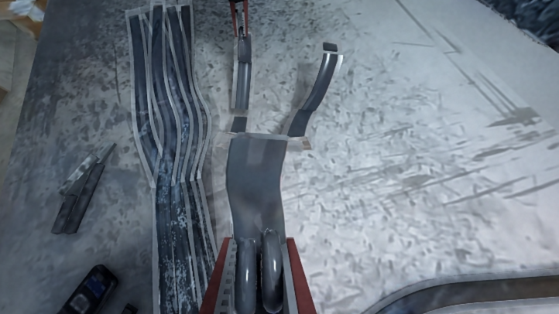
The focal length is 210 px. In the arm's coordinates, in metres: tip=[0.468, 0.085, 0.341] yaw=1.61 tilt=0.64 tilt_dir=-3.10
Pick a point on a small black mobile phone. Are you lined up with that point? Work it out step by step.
Small black mobile phone: pixel (96, 298)
Where the gripper would land if lowered straight down: (261, 238)
Offset right in the image ≈ -0.234 m
Offset up in the image ≈ -0.073 m
Image right, in the arm's axes = (cos(yaw), sin(yaw)) = (cos(1.61), sin(1.61)) = (-0.039, 0.999)
Image up, in the arm's axes = (-sin(yaw), cos(yaw)) = (-0.999, -0.039)
Move = offset right × image right + offset up × image up = -0.234 × (-0.039, 0.999) + (-0.073) × (-0.999, -0.039) = (0.082, -0.231) m
New position = tip + move = (0.468, 0.085) + (0.082, -0.231) = (0.550, -0.146) m
Length of the move = √(0.082² + (-0.231)²) = 0.245 m
Lined up (within 0.02 m)? 0.245 ≥ 0.02, so no
